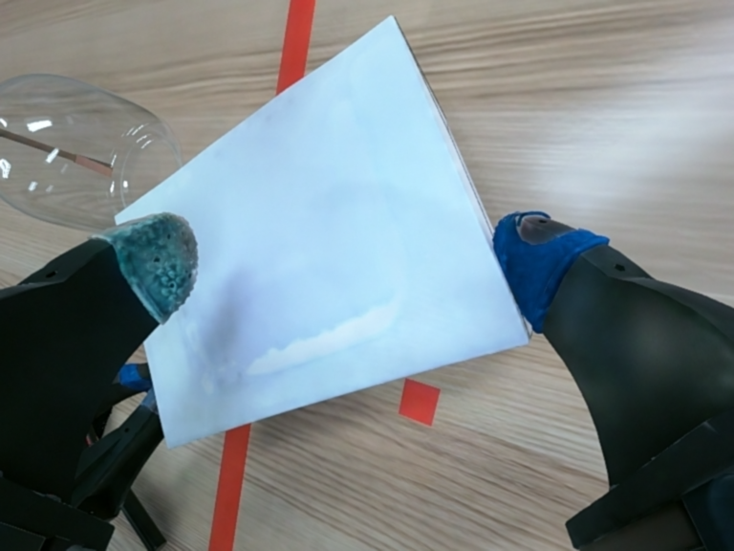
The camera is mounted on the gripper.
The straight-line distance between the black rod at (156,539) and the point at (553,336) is 30.1 centimetres.
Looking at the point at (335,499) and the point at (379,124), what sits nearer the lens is the point at (379,124).
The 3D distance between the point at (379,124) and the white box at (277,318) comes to 7.6 centimetres.
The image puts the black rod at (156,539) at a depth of 25.7 centimetres.
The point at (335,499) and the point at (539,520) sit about 10.6 centimetres from each other.
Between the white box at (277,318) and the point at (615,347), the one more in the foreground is the point at (615,347).
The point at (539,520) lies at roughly 16.7 centimetres from the camera.
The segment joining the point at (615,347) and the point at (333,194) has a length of 9.2 centimetres.
